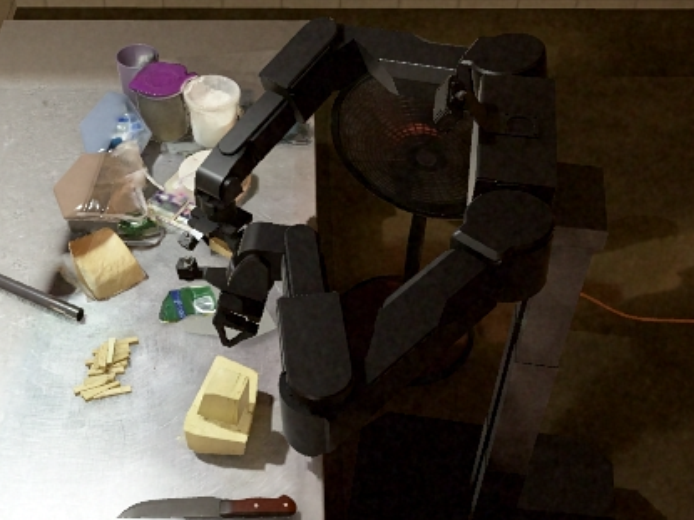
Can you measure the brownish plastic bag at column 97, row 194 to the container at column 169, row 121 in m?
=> 0.27 m
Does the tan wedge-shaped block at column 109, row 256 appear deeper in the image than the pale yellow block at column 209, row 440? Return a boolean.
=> true
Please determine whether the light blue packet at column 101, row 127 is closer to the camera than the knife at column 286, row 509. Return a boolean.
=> false
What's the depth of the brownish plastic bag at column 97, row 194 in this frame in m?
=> 1.93 m
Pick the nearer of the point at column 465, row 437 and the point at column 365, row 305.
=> the point at column 465, row 437
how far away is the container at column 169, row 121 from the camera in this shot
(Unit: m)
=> 2.12 m
